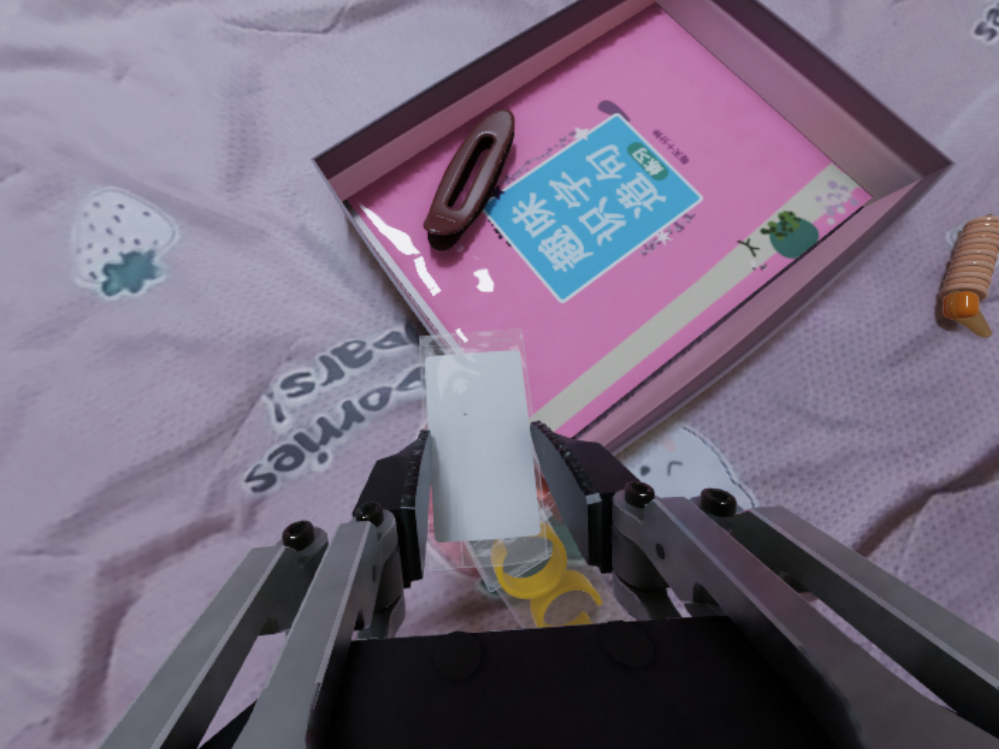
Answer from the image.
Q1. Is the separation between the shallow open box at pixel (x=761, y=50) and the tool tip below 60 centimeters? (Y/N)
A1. Y

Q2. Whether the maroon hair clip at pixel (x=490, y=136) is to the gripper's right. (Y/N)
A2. Y

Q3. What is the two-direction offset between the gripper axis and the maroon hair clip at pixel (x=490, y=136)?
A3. right: 1.7 centimeters / up: 16.7 centimeters

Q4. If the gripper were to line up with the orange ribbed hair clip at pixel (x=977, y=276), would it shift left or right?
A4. right

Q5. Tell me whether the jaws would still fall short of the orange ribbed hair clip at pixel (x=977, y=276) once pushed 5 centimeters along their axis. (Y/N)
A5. Y

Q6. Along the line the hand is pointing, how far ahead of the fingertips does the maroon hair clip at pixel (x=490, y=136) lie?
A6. 12.5 centimeters

